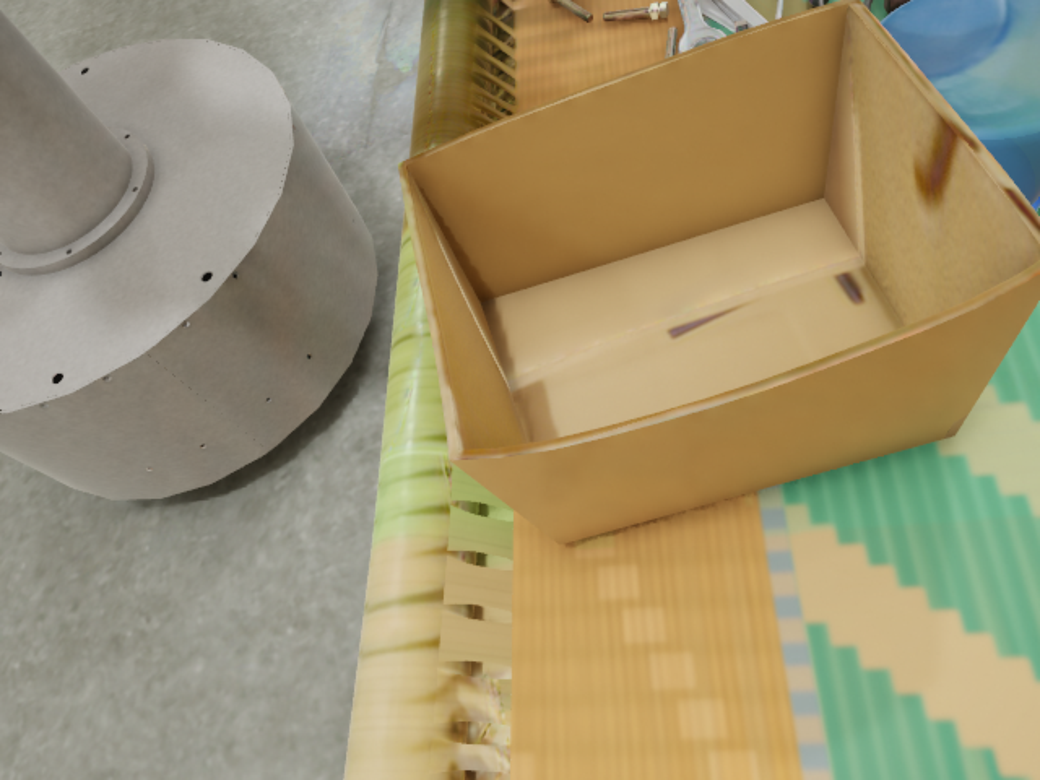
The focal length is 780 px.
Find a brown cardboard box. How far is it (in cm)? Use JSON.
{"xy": [810, 202], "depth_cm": 36.9}
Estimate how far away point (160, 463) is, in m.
0.821
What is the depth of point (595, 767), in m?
0.295
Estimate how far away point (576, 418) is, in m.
0.343
